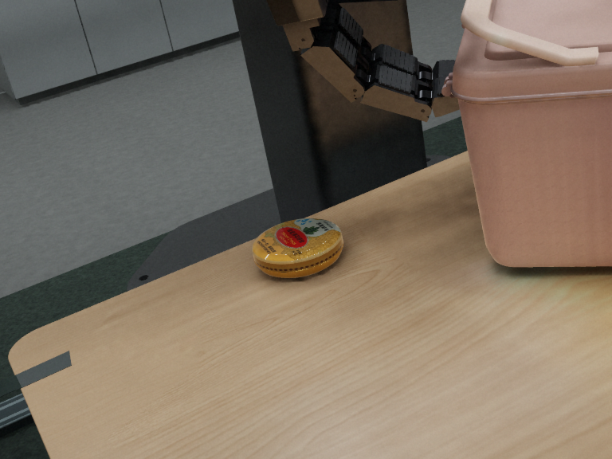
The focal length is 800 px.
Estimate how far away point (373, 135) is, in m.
0.845
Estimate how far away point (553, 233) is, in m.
0.527
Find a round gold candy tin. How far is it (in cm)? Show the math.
Location: (292, 240)
Endpoints: (253, 257), (342, 239)
Size in the image = √((342 - 253)² + (257 - 239)²) = 91 px
True size ≈ 7.0 cm
Distance = focal length × true size / size in the image = 800 × 7.0 / 91 = 61.5 cm
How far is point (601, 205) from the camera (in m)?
0.508
